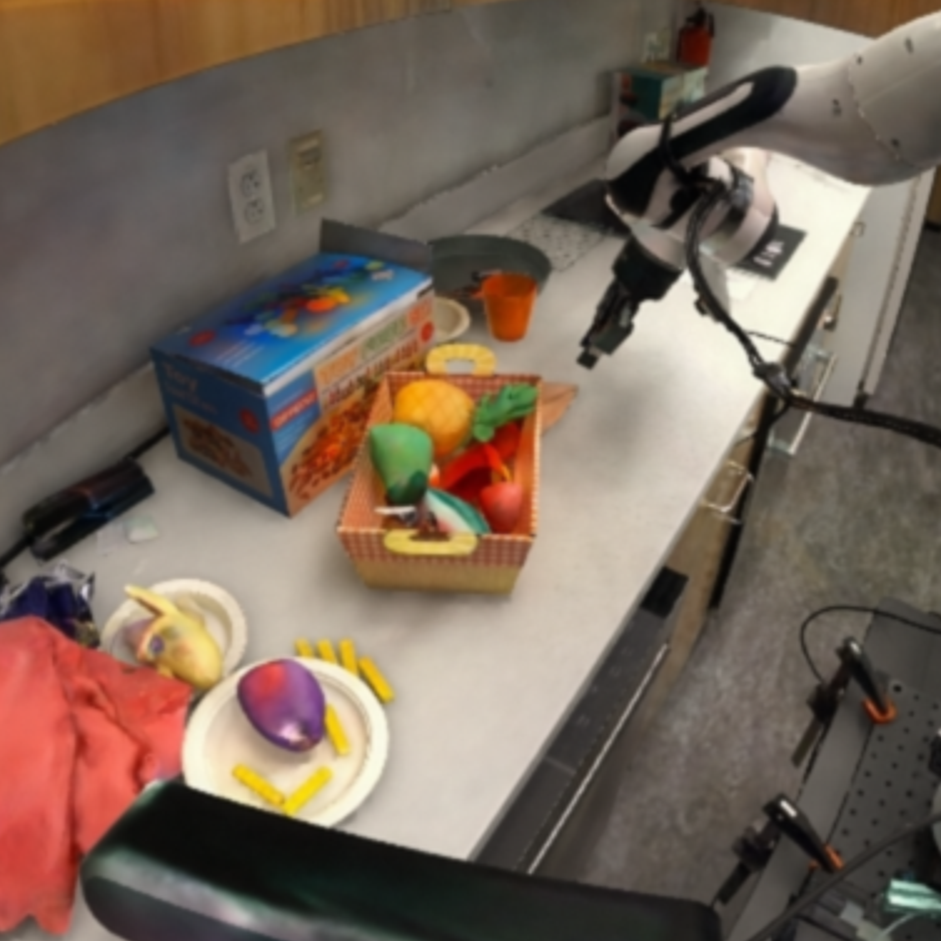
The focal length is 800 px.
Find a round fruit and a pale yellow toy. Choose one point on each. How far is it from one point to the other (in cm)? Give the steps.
Round fruit: at (438, 415), depth: about 82.6 cm
Pale yellow toy: at (173, 650), depth: about 65.3 cm
Difference across the image: about 31.4 cm
Depth difference = 82.6 - 65.3 = 17.3 cm
Distance = sqrt(difference across the image^2 + depth difference^2) = sqrt(31.4^2 + 17.3^2) = 35.9 cm
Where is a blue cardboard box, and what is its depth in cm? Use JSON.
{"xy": [315, 353], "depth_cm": 78.6}
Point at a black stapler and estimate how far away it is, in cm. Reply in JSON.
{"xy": [93, 505], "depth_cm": 83.1}
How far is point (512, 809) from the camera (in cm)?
68.8
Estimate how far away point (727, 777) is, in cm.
159.7
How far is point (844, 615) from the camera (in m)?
1.922
